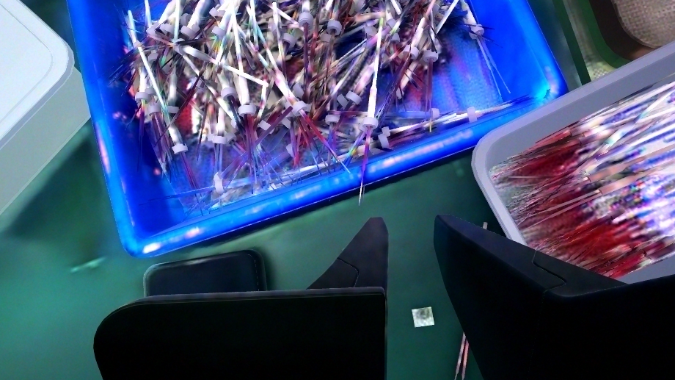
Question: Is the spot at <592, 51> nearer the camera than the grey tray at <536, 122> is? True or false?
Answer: false

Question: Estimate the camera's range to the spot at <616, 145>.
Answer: approx. 212 mm

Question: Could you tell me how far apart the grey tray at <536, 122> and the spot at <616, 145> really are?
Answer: approx. 73 mm

